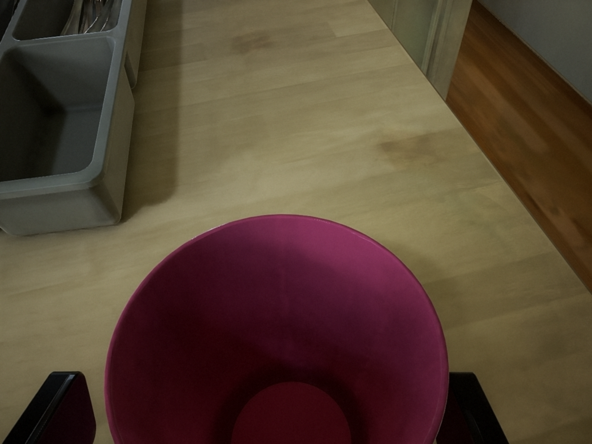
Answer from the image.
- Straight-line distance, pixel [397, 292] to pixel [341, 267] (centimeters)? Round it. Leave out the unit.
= 2
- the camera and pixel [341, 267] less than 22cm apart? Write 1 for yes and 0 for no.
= 1
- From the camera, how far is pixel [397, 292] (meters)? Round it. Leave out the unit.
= 0.13
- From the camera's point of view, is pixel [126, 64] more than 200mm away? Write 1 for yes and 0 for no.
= 1
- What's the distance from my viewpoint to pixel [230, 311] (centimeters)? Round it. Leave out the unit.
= 15
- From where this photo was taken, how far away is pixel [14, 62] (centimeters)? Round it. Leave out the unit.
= 27
